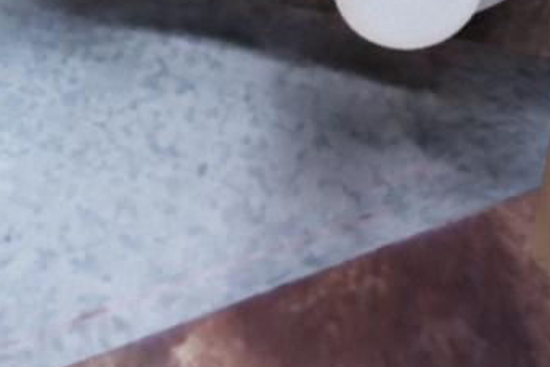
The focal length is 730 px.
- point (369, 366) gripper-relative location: right 0.09 m, down 0.19 m, forward 0.17 m
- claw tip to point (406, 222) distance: 0.38 m
